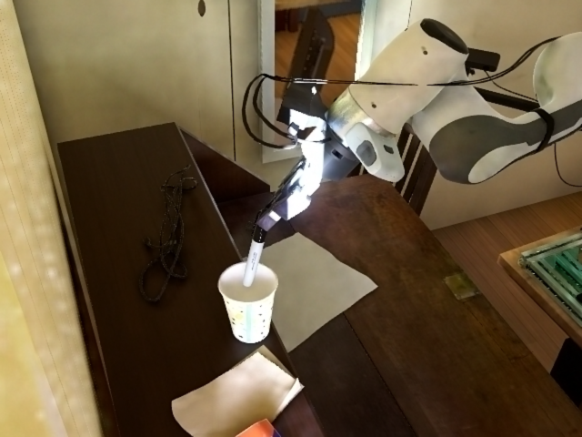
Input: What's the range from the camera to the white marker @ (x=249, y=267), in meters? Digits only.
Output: 0.98
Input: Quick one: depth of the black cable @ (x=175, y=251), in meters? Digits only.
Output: 1.20
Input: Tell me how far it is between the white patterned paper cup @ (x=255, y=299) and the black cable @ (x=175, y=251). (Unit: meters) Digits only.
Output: 0.20
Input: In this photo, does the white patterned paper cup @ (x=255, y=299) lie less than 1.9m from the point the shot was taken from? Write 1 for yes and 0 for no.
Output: 1
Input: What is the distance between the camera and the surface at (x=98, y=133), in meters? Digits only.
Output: 1.98
